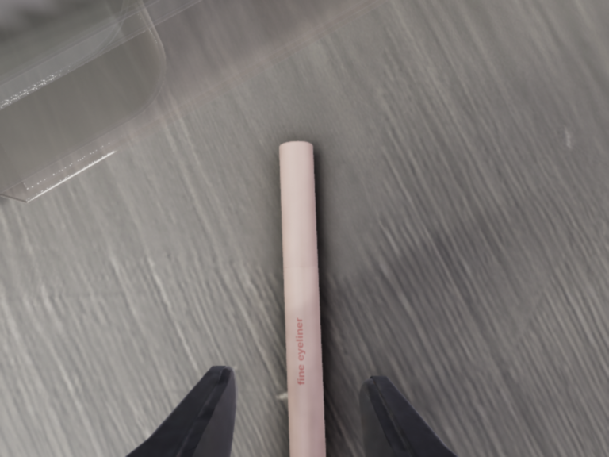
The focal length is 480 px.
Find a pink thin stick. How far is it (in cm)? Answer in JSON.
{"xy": [301, 427], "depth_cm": 15.9}
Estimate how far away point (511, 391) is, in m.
0.175
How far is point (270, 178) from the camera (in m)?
0.179
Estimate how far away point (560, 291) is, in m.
0.179
